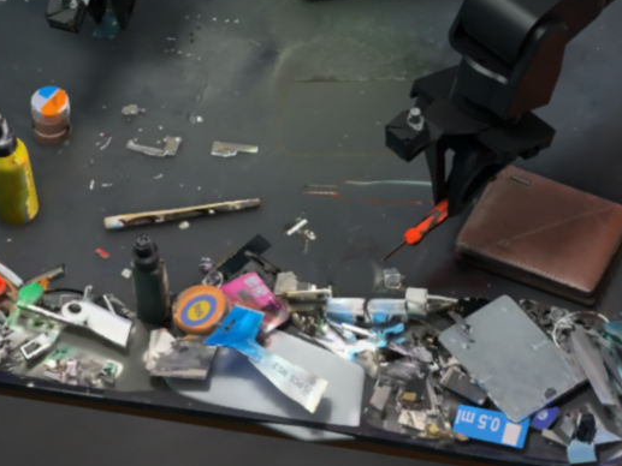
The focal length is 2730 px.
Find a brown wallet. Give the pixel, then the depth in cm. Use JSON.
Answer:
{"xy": [576, 264], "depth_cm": 217.6}

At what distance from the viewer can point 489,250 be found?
2.19m

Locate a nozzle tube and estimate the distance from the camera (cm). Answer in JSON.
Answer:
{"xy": [385, 309], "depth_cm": 216.8}

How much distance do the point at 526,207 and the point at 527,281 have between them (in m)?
0.07

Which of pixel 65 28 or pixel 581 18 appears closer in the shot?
pixel 581 18

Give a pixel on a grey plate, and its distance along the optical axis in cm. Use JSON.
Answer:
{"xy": [537, 380], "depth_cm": 212.4}

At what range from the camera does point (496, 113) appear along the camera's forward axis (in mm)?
2062

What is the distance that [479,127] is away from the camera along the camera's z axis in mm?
2074

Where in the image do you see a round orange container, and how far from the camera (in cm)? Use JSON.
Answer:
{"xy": [199, 310], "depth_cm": 216.3}

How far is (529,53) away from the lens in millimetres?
2033

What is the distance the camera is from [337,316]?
2169 millimetres

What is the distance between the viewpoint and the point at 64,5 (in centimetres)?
219.5

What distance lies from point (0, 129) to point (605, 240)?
49.2cm

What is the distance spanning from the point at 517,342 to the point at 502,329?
1.8 cm

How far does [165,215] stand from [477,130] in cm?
30.5

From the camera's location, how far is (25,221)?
2.25m

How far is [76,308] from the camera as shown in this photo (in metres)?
2.18

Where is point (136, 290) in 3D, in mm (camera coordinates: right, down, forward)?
(-138, 45, 2158)

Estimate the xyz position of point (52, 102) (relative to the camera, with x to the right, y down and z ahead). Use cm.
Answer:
(-21.6, -10.9, 227.7)
